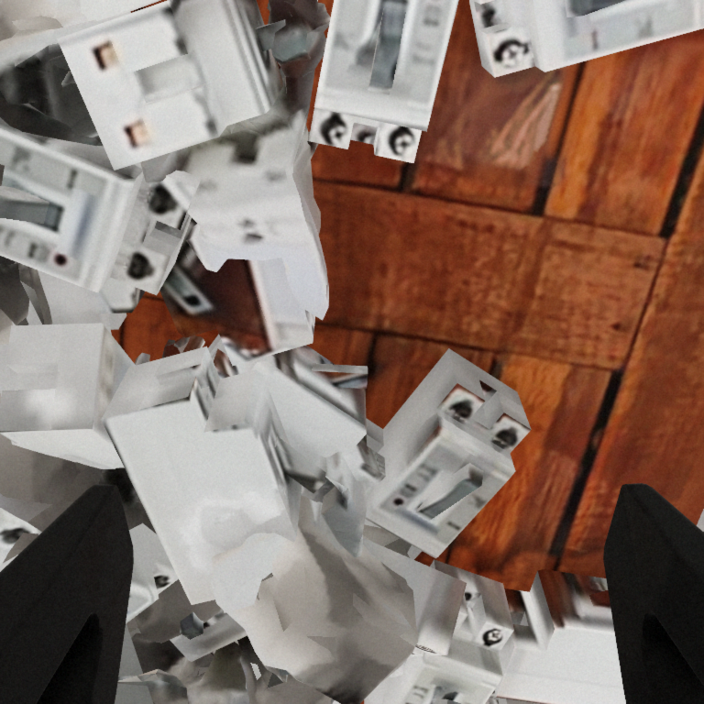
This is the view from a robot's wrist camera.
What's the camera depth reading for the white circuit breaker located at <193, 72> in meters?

0.201 metres

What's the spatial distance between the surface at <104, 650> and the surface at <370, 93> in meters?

0.169 metres

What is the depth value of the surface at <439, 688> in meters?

0.320 metres

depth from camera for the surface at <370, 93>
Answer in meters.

0.225 metres

